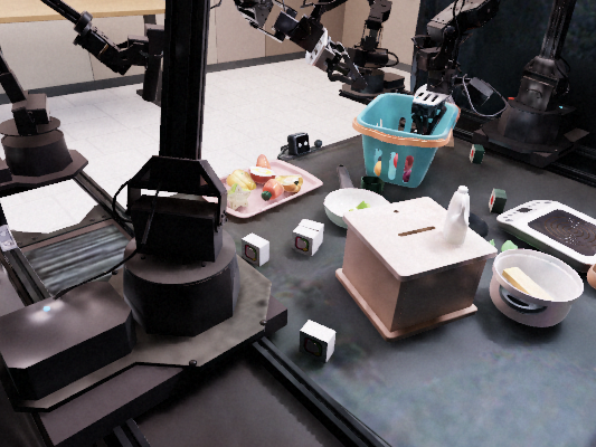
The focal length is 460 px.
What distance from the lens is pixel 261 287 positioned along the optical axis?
59.0 centimetres

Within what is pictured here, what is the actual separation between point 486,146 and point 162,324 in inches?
35.64

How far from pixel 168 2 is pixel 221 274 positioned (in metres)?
0.281

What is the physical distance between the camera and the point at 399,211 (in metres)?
0.642

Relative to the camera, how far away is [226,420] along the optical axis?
481 mm

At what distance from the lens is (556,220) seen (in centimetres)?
79.0

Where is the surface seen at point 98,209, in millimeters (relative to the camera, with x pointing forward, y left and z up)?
(815, 349, 24)

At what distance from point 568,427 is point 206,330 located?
41.2 centimetres

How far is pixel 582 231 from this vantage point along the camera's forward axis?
2.501ft

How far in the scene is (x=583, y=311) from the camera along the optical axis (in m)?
0.642

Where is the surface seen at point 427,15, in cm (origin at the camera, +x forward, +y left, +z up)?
(137.1, -39.5, 63.3)

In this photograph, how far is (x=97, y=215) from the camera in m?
0.800

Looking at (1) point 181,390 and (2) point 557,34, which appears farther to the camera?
(2) point 557,34

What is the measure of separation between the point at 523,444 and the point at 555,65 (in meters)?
0.844

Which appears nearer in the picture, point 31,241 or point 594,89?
point 31,241

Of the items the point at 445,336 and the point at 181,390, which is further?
the point at 445,336

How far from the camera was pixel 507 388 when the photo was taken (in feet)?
1.722
